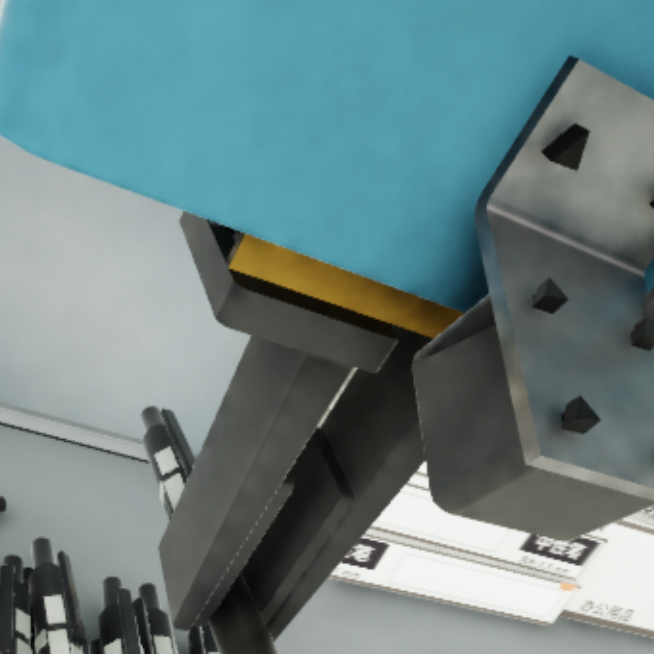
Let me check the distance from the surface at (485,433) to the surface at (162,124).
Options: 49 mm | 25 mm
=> 49 mm
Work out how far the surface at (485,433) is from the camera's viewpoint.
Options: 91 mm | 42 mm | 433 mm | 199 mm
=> 91 mm
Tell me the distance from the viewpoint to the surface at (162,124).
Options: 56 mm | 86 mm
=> 86 mm
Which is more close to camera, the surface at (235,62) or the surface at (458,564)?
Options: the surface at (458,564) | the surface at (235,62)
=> the surface at (235,62)
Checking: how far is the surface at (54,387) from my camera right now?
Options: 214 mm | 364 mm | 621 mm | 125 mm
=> 364 mm
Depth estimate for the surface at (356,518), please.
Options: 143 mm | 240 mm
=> 143 mm
